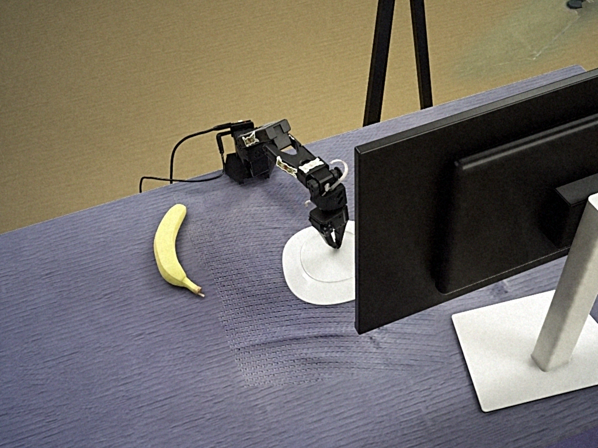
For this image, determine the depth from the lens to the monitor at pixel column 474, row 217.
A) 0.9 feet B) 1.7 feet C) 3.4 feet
C
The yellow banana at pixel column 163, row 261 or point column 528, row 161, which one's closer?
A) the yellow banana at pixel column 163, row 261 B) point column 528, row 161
B
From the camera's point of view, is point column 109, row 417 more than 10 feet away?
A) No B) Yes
A
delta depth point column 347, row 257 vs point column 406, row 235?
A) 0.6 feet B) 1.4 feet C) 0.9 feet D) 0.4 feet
B
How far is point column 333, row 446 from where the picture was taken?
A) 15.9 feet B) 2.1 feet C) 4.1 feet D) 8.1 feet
C
